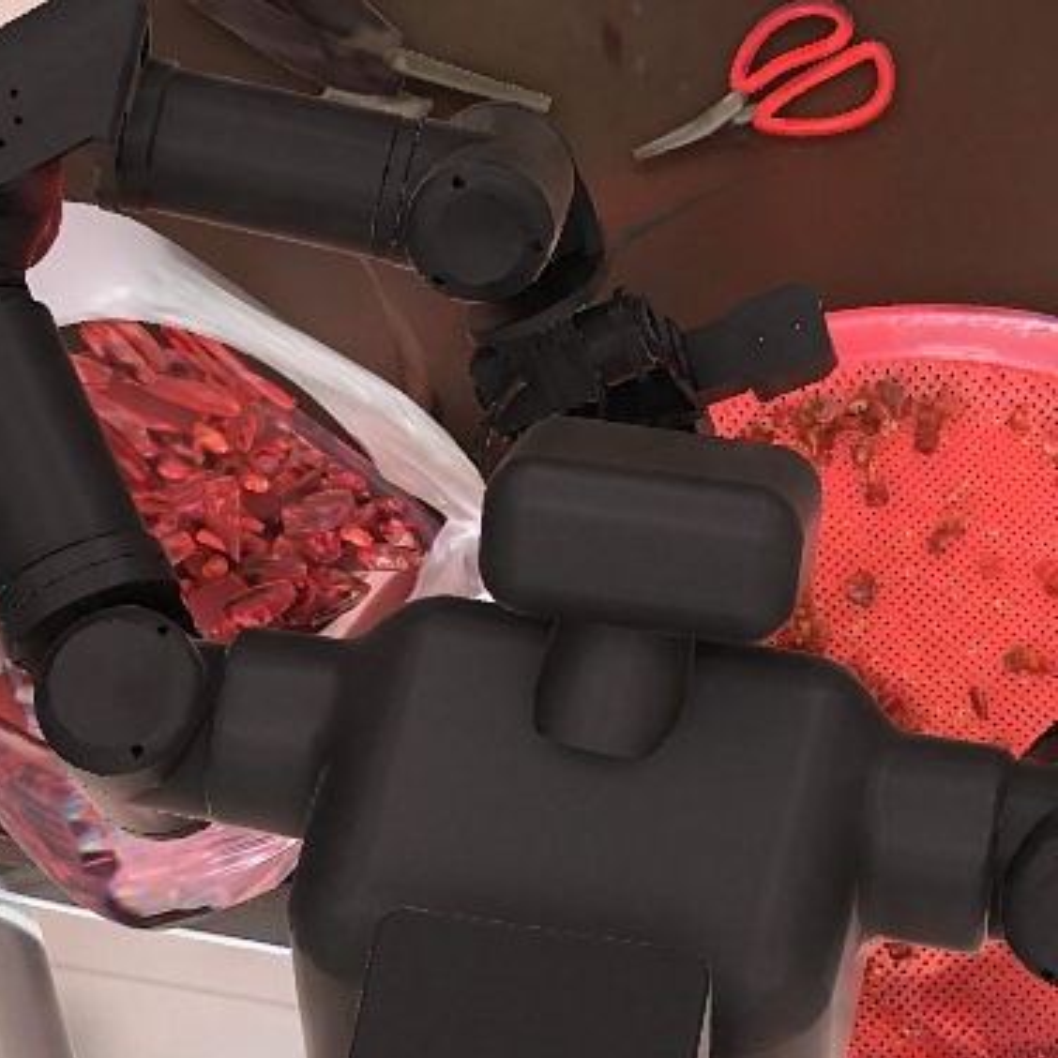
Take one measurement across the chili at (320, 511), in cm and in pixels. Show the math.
True size: about 4.1 cm
Opposite edges: (284, 520), (354, 503)
Size in pixels = sqrt((354 - 284)^2 + (520 - 503)^2) = 72 px
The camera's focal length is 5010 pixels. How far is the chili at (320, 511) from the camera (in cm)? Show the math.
Distance = focal length * true size / size in pixels = 5010 * 4.1 / 72 = 285.3 cm
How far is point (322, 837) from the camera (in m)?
2.34
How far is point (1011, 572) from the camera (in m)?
2.94
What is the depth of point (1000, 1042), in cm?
280.2
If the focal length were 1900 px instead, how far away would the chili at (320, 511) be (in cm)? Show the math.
Distance = focal length * true size / size in pixels = 1900 * 4.1 / 72 = 108.2 cm
